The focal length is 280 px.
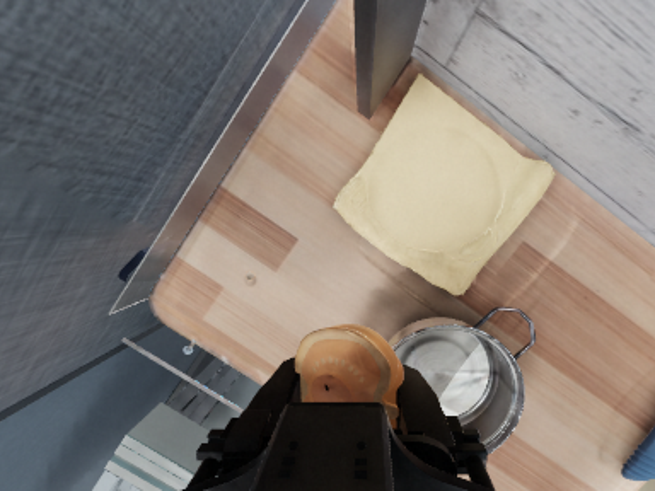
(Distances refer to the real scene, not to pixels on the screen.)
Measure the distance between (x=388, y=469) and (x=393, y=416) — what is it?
0.056 metres

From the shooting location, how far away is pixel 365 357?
0.363 feet

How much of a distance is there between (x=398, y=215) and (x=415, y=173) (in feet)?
0.097

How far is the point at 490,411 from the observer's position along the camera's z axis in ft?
0.611

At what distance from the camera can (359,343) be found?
0.111 meters

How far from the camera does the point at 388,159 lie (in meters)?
0.179

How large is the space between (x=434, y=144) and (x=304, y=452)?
17.3cm

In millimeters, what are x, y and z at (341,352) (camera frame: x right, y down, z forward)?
(7, 44, 116)

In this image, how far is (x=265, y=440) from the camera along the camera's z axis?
0.327ft

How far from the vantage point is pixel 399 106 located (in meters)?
0.172

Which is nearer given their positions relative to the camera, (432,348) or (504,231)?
(504,231)

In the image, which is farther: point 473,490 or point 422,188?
point 422,188

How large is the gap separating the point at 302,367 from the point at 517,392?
0.475 ft

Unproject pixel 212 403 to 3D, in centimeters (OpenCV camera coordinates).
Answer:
(-13.1, 18.5, 35.4)

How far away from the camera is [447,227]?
0.586 feet

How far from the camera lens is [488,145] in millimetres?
166

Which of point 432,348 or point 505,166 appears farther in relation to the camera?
point 432,348
